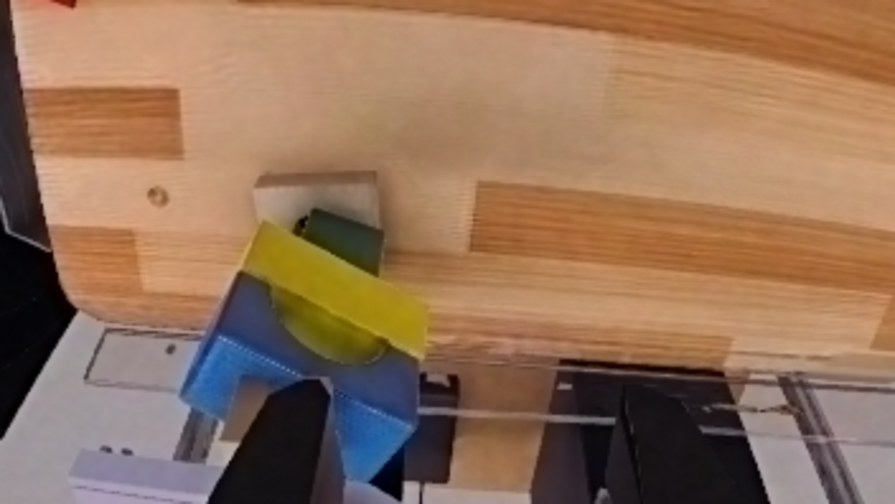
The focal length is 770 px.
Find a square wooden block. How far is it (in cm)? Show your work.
Pixel: (283, 197)
Edge pixels: (256, 206), (378, 201)
Span in the image = √((378 - 256)² + (206 - 201)²) = 122 px
Physical span ≈ 4.4 cm
Depth = focal length · physical span / span in the image = 770 · 4.4 / 122 = 27.8 cm
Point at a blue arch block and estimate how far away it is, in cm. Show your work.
Pixel: (377, 385)
Edge pixels: (206, 333), (408, 435)
Span in the image = √((408 - 206)² + (435 - 333)²) = 226 px
Physical span ≈ 6.1 cm
Depth = focal length · physical span / span in the image = 770 · 6.1 / 226 = 20.8 cm
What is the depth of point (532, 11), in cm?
23.6
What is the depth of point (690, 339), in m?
0.32
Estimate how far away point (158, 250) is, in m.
0.29
